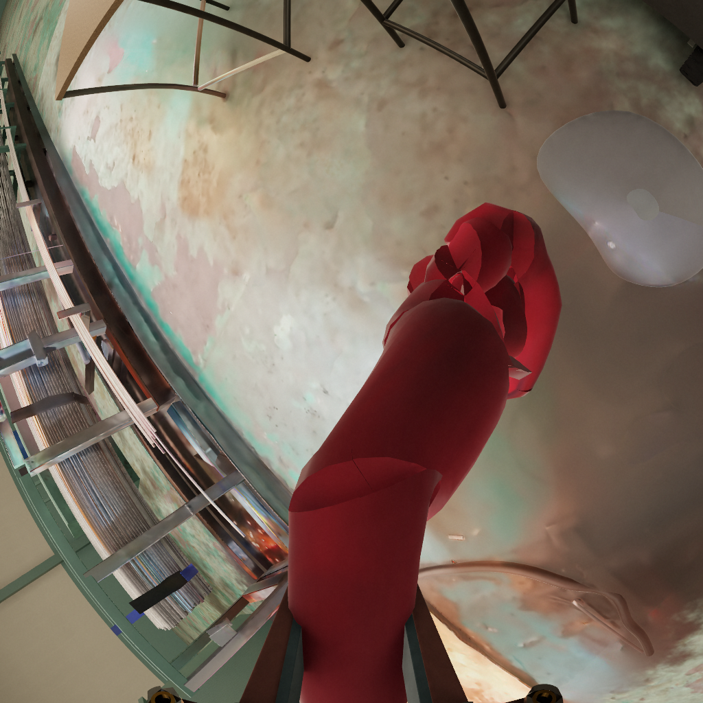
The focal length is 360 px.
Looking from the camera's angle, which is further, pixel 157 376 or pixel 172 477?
pixel 172 477

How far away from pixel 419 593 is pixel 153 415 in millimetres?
1866

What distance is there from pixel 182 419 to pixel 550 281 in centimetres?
136.3

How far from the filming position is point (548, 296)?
0.27m

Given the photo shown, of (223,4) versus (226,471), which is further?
(226,471)

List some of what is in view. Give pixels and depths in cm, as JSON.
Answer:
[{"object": "pale grey rounded blob", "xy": [625, 152], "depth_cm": 39.0}, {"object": "hose", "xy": [532, 572], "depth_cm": 77.3}, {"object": "low stool", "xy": [382, 19], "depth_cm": 47.3}]

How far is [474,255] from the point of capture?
0.811ft

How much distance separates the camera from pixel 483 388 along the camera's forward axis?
0.428 ft

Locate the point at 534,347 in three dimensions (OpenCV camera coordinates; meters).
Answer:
(0.163, -0.003, 0.293)

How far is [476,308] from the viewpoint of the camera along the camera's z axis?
0.22 metres

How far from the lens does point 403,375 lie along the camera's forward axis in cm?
12.7

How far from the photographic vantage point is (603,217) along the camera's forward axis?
451 mm

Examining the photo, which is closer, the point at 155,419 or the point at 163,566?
the point at 163,566

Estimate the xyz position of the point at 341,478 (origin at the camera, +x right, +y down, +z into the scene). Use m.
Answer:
(-0.003, 0.038, 0.104)

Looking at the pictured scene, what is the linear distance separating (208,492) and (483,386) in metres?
1.26

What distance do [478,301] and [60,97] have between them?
891 mm

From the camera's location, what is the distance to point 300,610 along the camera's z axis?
9.0 centimetres

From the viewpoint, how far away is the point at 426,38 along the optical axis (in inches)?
18.17
